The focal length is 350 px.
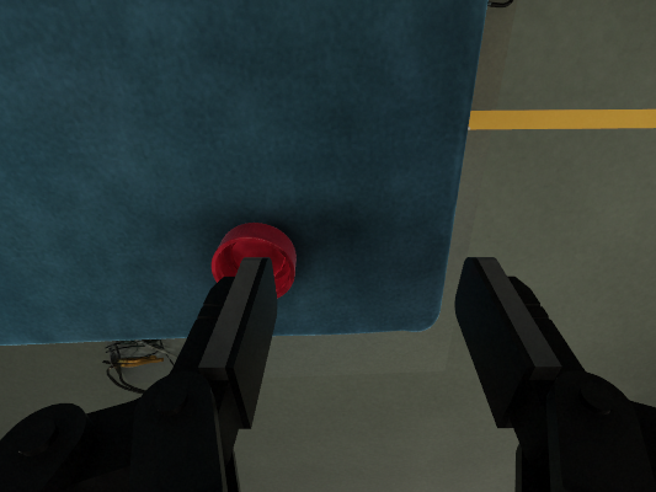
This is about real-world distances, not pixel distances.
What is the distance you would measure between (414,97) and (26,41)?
11.9 centimetres

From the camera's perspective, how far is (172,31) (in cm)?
10.6

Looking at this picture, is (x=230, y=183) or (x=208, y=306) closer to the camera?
(x=208, y=306)

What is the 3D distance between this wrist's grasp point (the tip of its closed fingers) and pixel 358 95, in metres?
0.063

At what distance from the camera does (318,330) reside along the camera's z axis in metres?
0.175

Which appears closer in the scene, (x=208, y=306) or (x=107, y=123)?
(x=208, y=306)

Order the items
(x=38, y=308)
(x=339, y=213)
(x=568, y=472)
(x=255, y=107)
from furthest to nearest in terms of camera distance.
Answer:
(x=38, y=308)
(x=339, y=213)
(x=255, y=107)
(x=568, y=472)

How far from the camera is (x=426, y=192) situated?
0.437 ft

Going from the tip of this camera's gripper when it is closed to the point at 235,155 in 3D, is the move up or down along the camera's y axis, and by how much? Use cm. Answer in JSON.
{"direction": "up", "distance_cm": 4.4}

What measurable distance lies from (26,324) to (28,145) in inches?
3.78

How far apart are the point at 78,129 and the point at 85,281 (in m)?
0.070

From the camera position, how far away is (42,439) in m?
0.055

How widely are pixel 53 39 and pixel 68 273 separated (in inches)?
3.68

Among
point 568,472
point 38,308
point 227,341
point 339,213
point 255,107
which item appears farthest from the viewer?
point 38,308

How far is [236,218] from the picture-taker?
5.56 inches

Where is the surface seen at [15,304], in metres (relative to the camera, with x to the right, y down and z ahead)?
(-0.143, 0.027, 0.168)

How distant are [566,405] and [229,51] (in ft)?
0.401

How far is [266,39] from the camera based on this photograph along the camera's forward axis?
107 mm

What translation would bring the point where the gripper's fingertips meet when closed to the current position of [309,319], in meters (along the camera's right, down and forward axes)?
(-0.020, 0.023, 0.072)

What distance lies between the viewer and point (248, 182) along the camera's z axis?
133 millimetres

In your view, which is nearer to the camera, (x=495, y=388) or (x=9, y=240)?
(x=495, y=388)

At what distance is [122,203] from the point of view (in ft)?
0.454

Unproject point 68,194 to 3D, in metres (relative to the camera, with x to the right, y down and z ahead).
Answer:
(-0.097, -0.019, 0.137)

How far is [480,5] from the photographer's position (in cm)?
10.1

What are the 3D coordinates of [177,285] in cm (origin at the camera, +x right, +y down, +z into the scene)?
(-6.7, 1.8, 16.1)

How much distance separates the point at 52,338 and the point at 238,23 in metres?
0.174

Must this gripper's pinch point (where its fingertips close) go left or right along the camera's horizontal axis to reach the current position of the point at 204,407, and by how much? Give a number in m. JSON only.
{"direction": "left", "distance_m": 0.032}
